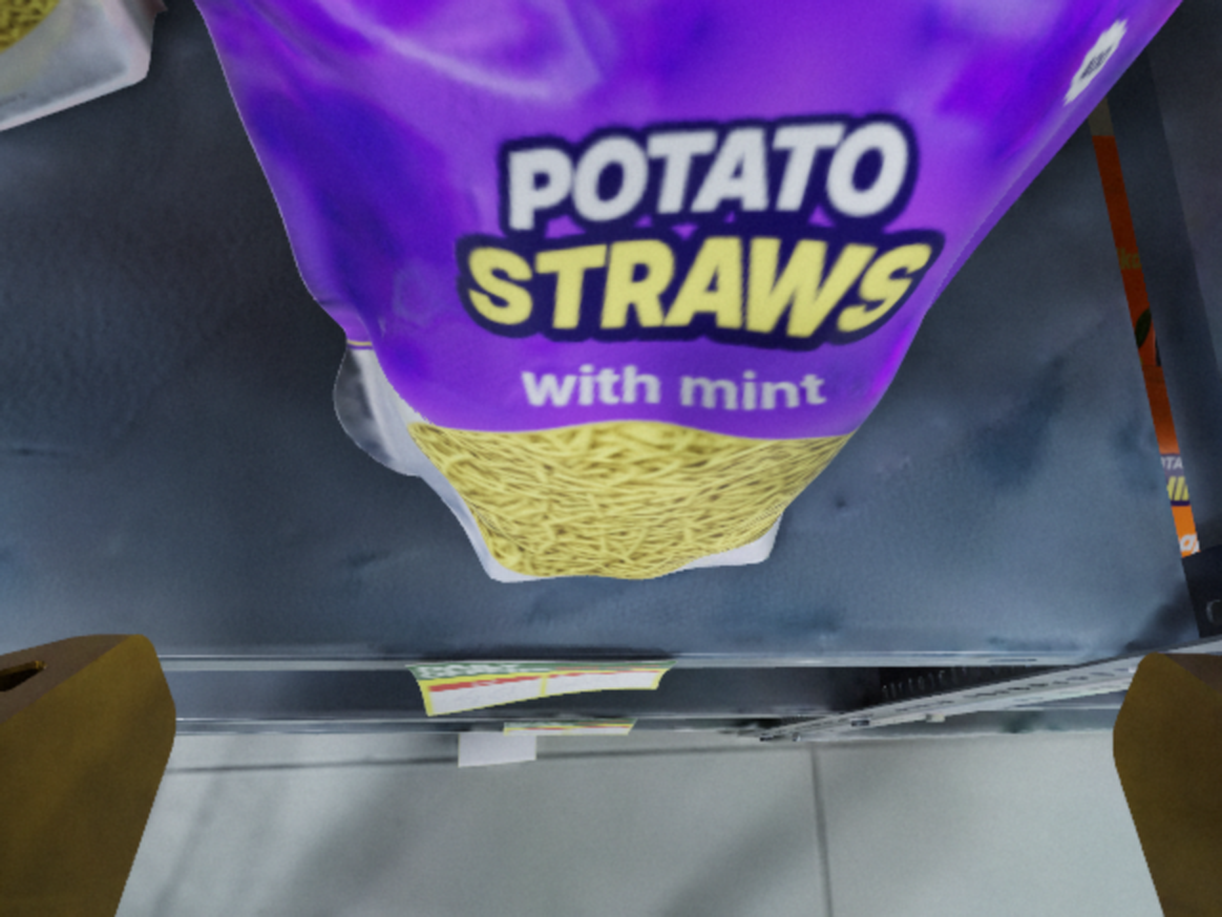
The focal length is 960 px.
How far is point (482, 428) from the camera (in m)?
0.23
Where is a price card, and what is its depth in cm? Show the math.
Location: (449, 692)
Opposite edges: (422, 689), (662, 674)
Size in pixels = √((662 - 422)² + (689 - 674)²) = 240 px
True size ≈ 9.4 cm
Depth = focal length × true size / size in pixels = 960 × 9.4 / 240 = 37.6 cm
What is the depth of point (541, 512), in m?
0.27
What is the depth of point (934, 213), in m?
0.17
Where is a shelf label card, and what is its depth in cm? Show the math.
Location: (600, 728)
Opposite edges: (504, 730), (633, 724)
Size in pixels = √((633 - 504)² + (730 - 724)²) = 129 px
True size ≈ 10.0 cm
Depth = focal length × true size / size in pixels = 960 × 10.0 / 129 = 74.4 cm
